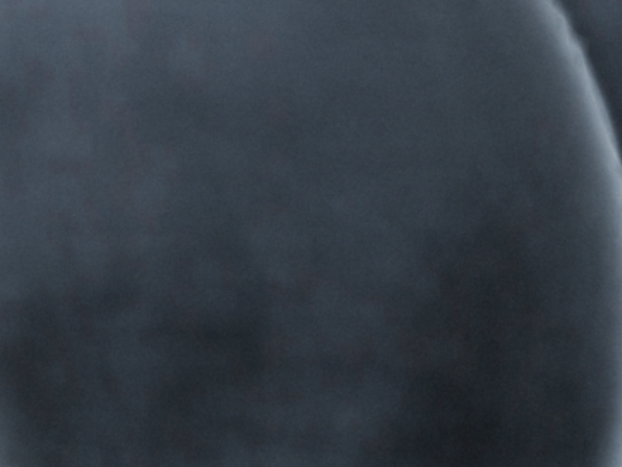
### Compute the depth of the spot at (399,370) in camera coordinates.
Looks like 7.1 cm.

### Is the spot at (95,155) in excess of 4 cm from the lens? Answer yes or no.
yes

### Give me the depth of the spot at (26,278).
It's about 7.2 cm away.

